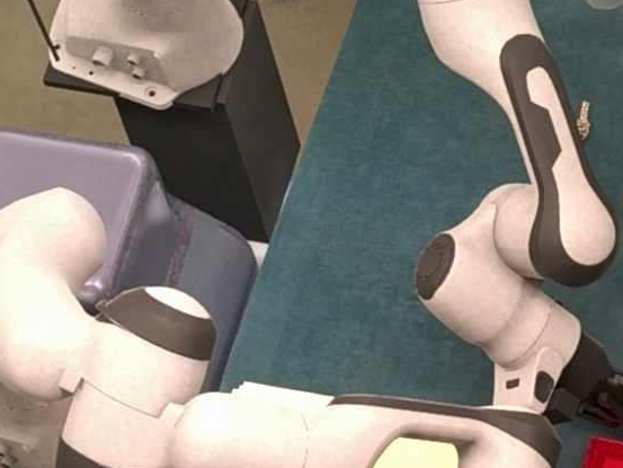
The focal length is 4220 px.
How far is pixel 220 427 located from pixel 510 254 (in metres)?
0.485

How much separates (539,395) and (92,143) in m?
0.687

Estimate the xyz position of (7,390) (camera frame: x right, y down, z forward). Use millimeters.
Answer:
(-319, 164, 4434)

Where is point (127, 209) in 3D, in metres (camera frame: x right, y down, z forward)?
(-0.205, -0.028, 4.716)

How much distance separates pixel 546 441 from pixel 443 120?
0.663 m

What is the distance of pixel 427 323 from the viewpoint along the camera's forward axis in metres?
4.616

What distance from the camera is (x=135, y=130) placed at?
4912 mm

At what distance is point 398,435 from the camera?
410.3cm

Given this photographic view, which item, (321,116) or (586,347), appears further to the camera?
(321,116)

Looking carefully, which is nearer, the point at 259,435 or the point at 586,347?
the point at 259,435

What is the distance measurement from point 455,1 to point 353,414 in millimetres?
474

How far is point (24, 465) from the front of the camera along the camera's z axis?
14.995ft

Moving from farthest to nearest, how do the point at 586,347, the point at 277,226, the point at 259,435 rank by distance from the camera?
the point at 277,226 → the point at 586,347 → the point at 259,435

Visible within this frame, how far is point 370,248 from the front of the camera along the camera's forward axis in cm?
467.2

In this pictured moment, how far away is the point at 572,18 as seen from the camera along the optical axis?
15.675 feet

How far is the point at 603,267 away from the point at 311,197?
51.7cm

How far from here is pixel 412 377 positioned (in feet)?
15.046

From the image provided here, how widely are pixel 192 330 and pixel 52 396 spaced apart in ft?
0.524

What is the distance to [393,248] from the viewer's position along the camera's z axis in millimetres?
4667

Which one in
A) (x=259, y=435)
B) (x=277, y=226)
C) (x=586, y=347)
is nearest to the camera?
(x=259, y=435)

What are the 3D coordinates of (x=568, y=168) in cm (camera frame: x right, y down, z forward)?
(26.0, -6.6, 427.9)

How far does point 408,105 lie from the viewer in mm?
4754
